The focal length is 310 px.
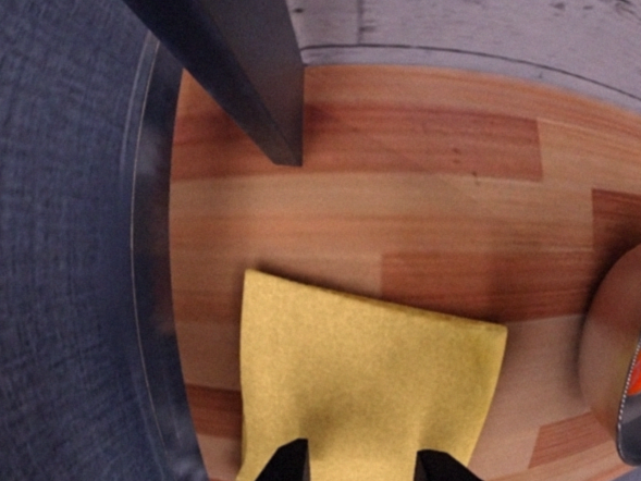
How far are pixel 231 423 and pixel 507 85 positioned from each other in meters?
0.197

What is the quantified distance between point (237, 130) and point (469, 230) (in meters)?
0.101

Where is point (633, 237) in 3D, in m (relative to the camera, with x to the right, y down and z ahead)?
(0.157, -0.003, 0.100)

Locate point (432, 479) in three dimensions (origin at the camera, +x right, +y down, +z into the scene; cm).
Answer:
(3.4, 7.7, 7.5)

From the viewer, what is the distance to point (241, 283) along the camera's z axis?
12.1cm

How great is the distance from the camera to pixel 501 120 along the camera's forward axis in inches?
4.27

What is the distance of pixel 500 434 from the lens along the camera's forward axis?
0.109m

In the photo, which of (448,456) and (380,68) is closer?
(448,456)

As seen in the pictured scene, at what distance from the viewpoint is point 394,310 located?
107 millimetres

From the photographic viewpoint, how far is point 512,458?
0.108 m

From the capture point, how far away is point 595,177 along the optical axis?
0.338ft

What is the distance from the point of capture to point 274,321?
0.363 ft

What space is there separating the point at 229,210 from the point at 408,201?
0.070 m

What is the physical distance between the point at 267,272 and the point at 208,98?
0.080 m

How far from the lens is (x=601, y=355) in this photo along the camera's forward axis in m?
0.080
